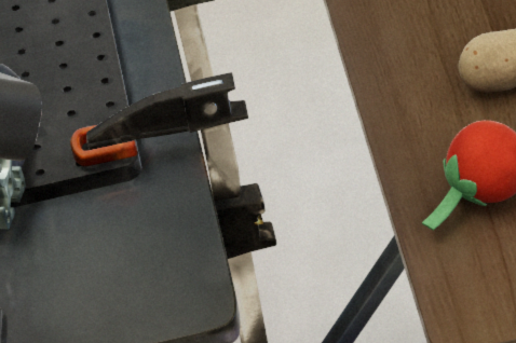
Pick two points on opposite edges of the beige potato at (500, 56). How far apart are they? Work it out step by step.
True size ≈ 4.0 cm
Edges: (497, 31), (506, 90)
Apparent size = √((506 − 497)² + (90 − 31)²) = 60 px
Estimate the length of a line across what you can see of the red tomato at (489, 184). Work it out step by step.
True size ≈ 4.8 cm
Edges: (443, 168), (515, 193)
Apparent size = √((515 − 443)² + (193 − 168)²) = 76 px
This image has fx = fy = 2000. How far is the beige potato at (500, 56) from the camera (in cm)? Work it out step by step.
Distance from the camera = focal length × true size ÷ apparent size = 2000 × 4.0 ÷ 60 = 133.3 cm
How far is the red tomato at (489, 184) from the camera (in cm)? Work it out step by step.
Distance from the camera = focal length × true size ÷ apparent size = 2000 × 4.8 ÷ 76 = 126.3 cm
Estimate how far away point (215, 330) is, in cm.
113.2
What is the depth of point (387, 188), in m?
1.296
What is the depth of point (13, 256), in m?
1.196
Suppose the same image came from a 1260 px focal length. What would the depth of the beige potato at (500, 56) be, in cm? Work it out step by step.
Distance from the camera = focal length × true size ÷ apparent size = 1260 × 4.0 ÷ 60 = 84.0 cm
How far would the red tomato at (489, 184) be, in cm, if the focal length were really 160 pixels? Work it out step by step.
Distance from the camera = focal length × true size ÷ apparent size = 160 × 4.8 ÷ 76 = 10.1 cm
